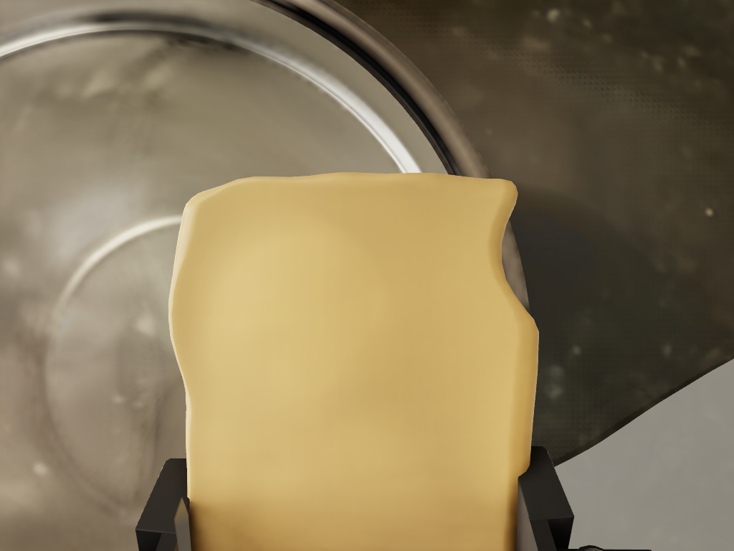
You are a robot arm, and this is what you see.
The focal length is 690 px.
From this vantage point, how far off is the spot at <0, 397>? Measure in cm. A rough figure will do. 31cm
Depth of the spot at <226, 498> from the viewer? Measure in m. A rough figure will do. 0.13m
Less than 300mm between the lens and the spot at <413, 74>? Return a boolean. true
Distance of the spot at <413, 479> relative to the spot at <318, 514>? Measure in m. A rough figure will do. 0.02m
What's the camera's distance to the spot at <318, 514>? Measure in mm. 129mm
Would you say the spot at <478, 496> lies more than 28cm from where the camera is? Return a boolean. false
